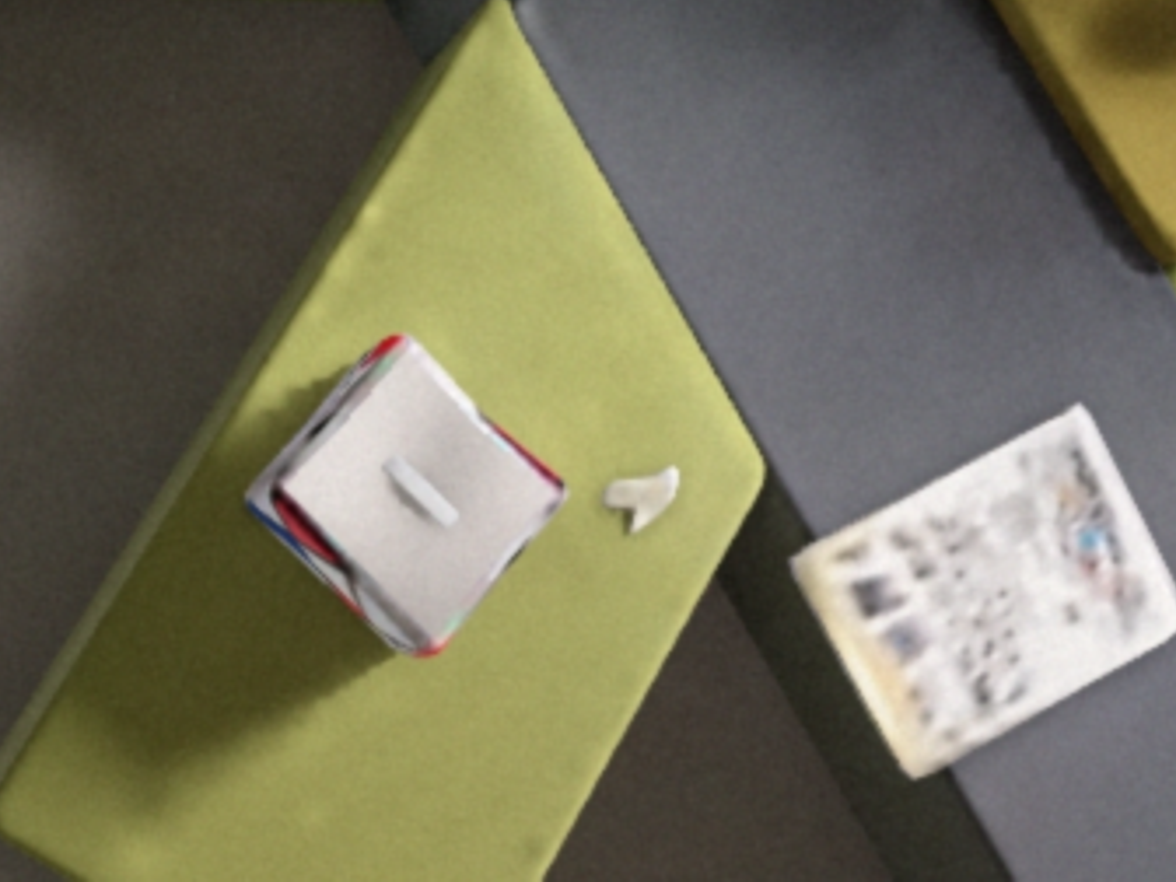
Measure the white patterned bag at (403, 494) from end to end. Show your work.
Real size ≈ 22.1 cm
Edge pixels: (315, 410), (496, 582)
Apparent size = √((496 − 315)² + (582 − 410)²) = 250 px
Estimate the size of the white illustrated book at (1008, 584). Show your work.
Real size ≈ 34.5 cm
Edge pixels: (846, 671), (1140, 514)
Apparent size = √((1140 − 846)² + (671 − 514)²) = 333 px
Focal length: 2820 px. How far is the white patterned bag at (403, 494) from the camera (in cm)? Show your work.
Depth = focal length × real size / apparent size = 2820 × 22.1 / 250 = 249.3 cm
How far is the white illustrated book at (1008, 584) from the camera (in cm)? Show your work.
Depth = focal length × real size / apparent size = 2820 × 34.5 / 333 = 292.2 cm
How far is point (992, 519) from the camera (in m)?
2.76
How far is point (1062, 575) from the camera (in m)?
2.77
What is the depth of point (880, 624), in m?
2.72
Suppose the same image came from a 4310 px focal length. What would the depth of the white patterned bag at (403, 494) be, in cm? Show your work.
Depth = focal length × real size / apparent size = 4310 × 22.1 / 250 = 381.0 cm
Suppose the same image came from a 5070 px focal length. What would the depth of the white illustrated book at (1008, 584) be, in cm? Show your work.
Depth = focal length × real size / apparent size = 5070 × 34.5 / 333 = 525.3 cm
